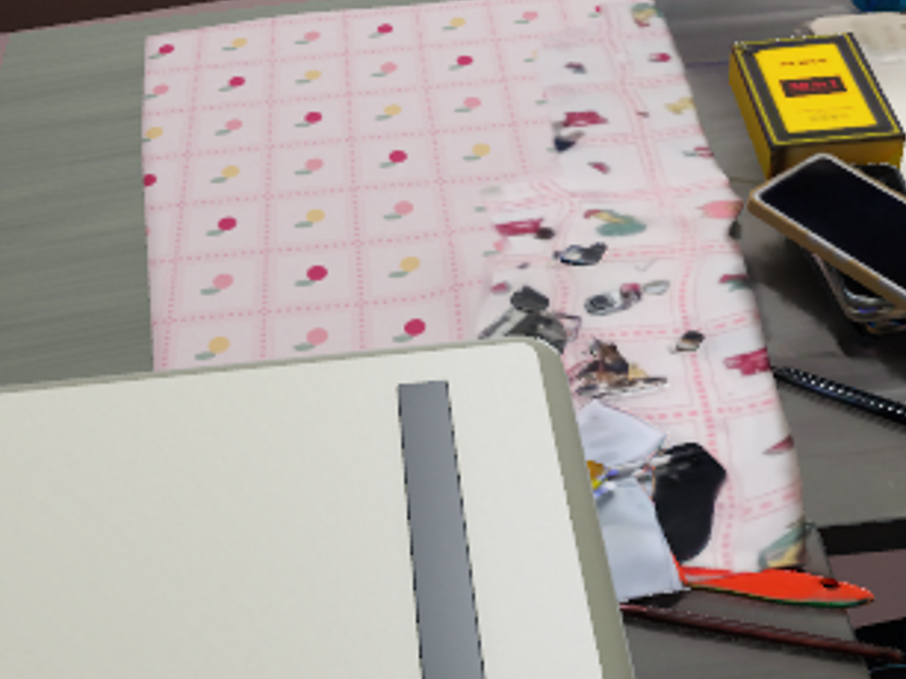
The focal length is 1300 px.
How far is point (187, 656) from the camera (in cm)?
52.3
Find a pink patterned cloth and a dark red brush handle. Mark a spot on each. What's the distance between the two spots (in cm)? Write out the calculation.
Pink patterned cloth: pixel (476, 187), depth ≈ 102.4 cm
Dark red brush handle: pixel (848, 648), depth ≈ 69.1 cm
Difference in the image plane ≈ 32.8 cm
Depth difference = 102.4 − 69.1 = 33.3 cm
Distance = √(difference in the image plane² + depth difference²) = √(32.8² + 33.3²) = 46.7 cm
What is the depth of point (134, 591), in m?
0.549
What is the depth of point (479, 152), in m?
1.057
